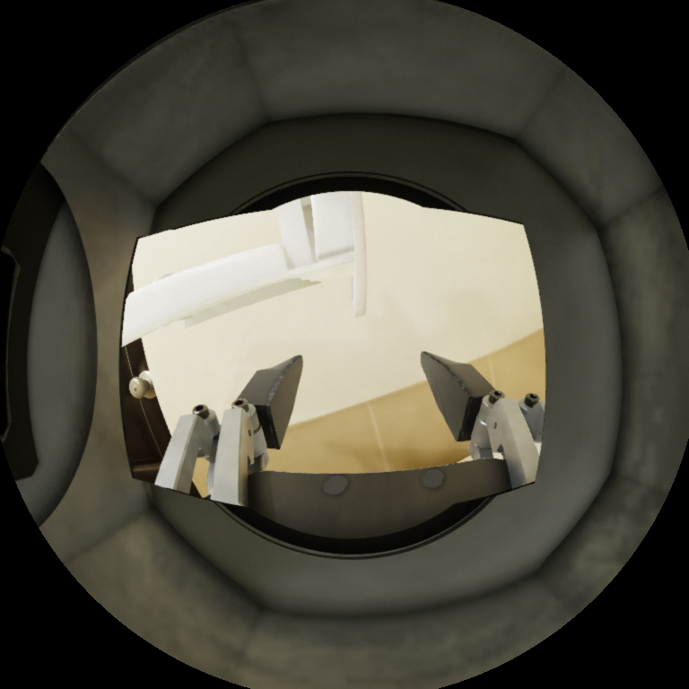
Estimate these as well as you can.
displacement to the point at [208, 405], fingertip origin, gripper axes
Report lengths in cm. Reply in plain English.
The fingertips need to go 27.8cm left, 20.0cm down and 22.4cm forward.
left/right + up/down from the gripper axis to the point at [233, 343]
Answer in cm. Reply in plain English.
The sideways and vertical offset from the gripper's axis to the point at [233, 343] is 21.9cm left and 8.9cm down.
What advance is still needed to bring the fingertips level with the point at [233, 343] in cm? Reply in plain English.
27.1cm ahead.
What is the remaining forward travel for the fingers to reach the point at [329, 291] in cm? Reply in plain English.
Close to 32.7cm.
